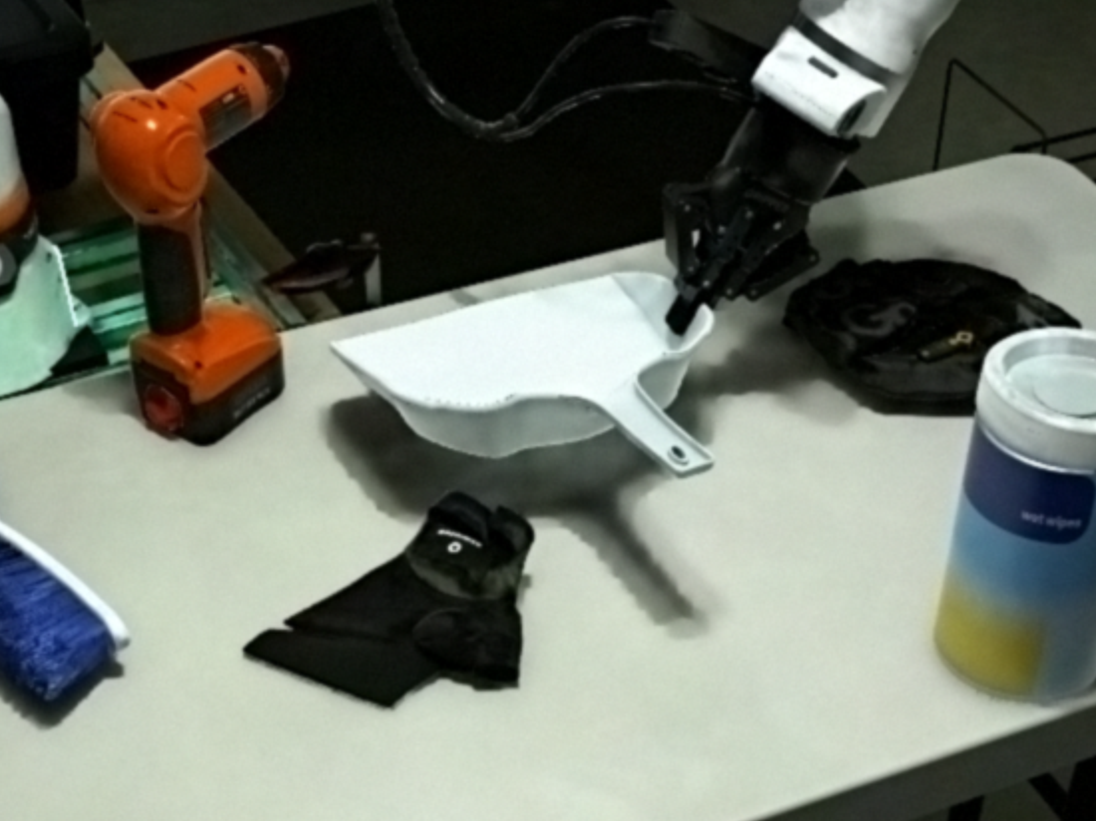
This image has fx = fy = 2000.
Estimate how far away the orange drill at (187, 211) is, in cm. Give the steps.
Real span ≈ 26.2 cm
Edges: (184, 440), (189, 70)
Apparent span = √((189 − 184)² + (440 − 70)²) = 370 px
Distance = focal length × real span ÷ apparent span = 2000 × 26.2 ÷ 370 = 141.6 cm
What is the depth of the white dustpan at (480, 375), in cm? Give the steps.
Real span ≈ 22.9 cm
Edges: (354, 375), (683, 375)
Apparent span = 683 − 354 = 329 px
Distance = focal length × real span ÷ apparent span = 2000 × 22.9 ÷ 329 = 139.2 cm
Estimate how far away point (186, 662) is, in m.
1.299
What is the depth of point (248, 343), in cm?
144.8
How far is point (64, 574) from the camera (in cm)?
128.9
